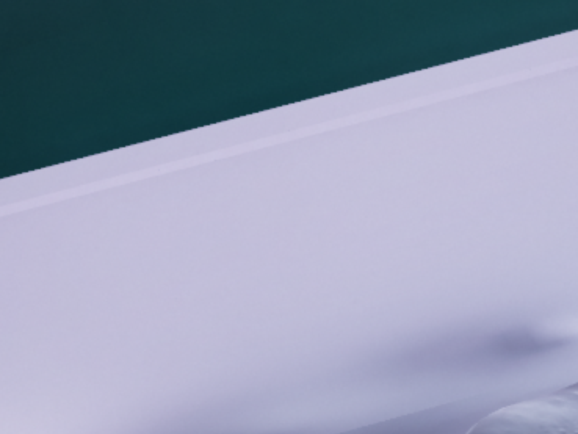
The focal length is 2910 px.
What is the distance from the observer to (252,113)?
9.548 feet

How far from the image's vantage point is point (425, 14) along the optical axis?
3.016 metres

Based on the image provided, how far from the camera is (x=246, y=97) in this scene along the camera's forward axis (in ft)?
9.622

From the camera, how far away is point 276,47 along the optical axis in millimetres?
2997

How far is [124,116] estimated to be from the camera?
293.0 centimetres

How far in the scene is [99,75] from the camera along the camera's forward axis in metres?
2.992

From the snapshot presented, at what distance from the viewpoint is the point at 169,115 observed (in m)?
2.924
